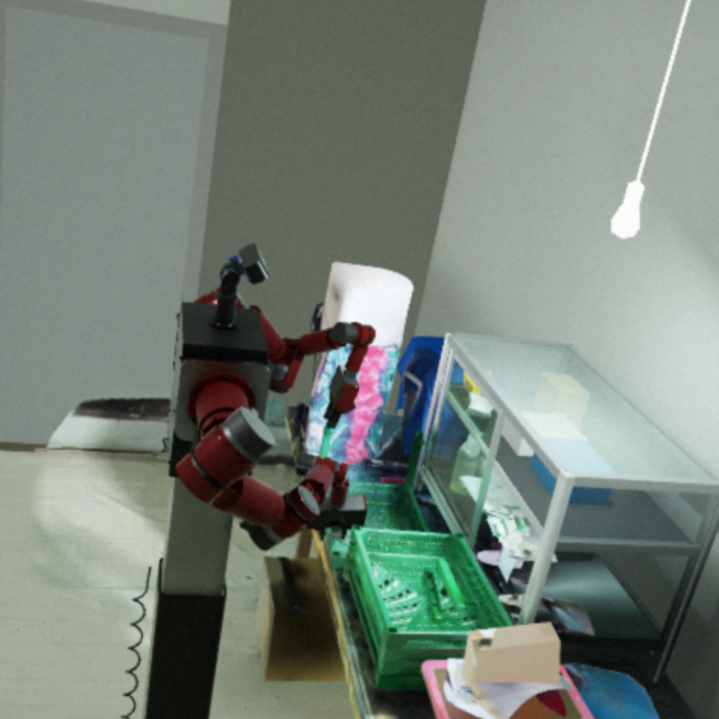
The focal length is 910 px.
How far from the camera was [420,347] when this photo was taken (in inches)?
117.66

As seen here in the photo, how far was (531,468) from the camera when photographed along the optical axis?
88.40 inches

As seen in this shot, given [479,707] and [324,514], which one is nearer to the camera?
[479,707]

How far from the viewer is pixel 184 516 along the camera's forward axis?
211.4cm

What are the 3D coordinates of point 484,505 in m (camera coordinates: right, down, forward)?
(0.323, 0.379, 2.355)

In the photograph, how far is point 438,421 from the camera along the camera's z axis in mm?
2671

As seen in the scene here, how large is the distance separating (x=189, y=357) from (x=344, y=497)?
59.4 centimetres

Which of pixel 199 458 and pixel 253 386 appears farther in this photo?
pixel 253 386

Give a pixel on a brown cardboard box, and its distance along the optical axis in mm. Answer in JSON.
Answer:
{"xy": [532, 658], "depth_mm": 1831}

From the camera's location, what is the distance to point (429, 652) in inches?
75.17

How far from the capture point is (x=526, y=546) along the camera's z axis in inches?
85.25

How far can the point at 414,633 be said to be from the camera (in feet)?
6.19

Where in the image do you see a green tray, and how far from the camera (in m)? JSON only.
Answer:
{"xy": [429, 637], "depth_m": 1.895}

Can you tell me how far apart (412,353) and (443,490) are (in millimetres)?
583

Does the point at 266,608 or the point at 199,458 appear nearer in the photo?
the point at 199,458

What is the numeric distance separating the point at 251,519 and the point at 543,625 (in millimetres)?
648

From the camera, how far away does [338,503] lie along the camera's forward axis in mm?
2253

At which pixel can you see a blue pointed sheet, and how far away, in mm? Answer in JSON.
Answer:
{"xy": [630, 698], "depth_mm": 1922}

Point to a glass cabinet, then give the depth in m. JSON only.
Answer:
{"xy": [462, 397], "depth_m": 2.498}

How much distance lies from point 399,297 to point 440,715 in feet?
4.38

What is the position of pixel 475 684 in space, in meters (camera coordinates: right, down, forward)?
(0.233, 0.657, 1.825)
